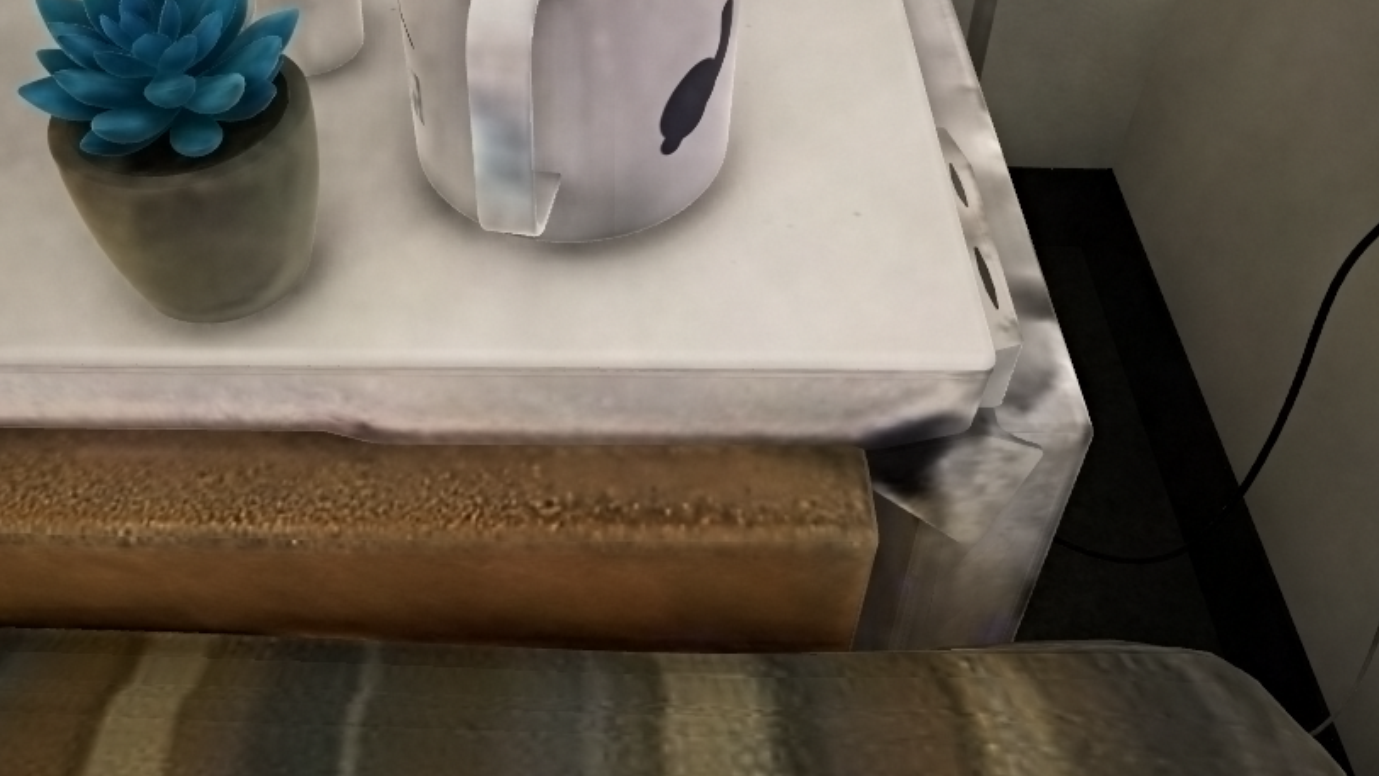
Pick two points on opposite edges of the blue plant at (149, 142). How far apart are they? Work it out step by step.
Actual size ≈ 6.0 cm
Endpoints: (52, 158), (315, 117)
Apparent size = √((315 - 52)² + (158 - 117)²) = 266 px
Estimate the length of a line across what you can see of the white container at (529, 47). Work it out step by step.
Actual size ≈ 8.3 cm
Endpoints: (404, 51), (736, 41)
Apparent size = √((736 - 404)² + (51 - 41)²) = 332 px
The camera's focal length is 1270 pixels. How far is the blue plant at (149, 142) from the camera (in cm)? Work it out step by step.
Distance = focal length · actual size / apparent size = 1270 · 6.0 / 266 = 28.6 cm
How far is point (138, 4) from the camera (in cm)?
28.0
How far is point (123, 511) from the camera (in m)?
0.330
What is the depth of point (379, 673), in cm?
32.0
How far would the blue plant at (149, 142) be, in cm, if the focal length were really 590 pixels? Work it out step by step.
Distance = focal length · actual size / apparent size = 590 · 6.0 / 266 = 13.3 cm
